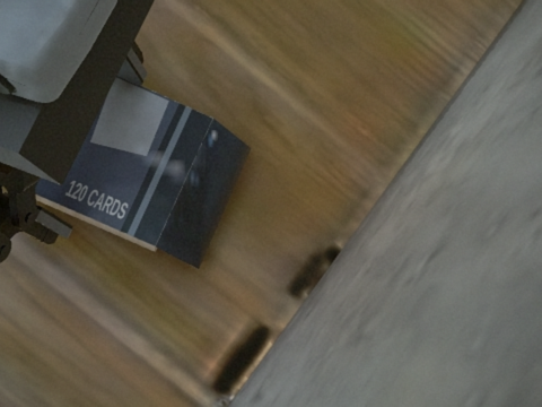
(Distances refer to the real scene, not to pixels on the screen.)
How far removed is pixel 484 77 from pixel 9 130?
31.2 centimetres

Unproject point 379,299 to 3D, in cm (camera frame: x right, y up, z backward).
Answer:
(4.6, -4.0, -27.8)

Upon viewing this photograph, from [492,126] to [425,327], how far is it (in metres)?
0.135

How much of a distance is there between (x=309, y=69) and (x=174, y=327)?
0.179 meters

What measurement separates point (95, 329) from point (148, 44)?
173mm

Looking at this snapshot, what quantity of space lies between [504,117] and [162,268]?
0.201 m

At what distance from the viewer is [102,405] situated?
14.23 inches

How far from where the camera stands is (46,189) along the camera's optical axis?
338 millimetres

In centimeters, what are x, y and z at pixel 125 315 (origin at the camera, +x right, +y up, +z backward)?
(-8.3, -6.4, -37.1)

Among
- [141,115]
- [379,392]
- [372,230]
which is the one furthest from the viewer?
[372,230]

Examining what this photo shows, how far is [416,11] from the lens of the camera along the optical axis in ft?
1.419

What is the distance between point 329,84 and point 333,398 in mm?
226

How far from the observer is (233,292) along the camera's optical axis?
384 mm

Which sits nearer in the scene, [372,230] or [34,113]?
[34,113]

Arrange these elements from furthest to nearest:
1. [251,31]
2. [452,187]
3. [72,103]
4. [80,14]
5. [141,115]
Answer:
[251,31] > [141,115] > [452,187] > [72,103] > [80,14]

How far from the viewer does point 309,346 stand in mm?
321

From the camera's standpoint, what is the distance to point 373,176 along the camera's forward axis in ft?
1.345

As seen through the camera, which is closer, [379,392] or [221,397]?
[379,392]

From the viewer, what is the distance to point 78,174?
342 millimetres

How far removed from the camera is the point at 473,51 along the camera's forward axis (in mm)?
435

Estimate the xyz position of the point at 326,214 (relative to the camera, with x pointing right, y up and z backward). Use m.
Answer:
(0.034, -0.007, -0.401)

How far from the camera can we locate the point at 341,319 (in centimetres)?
30.6

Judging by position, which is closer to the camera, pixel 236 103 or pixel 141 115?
pixel 141 115
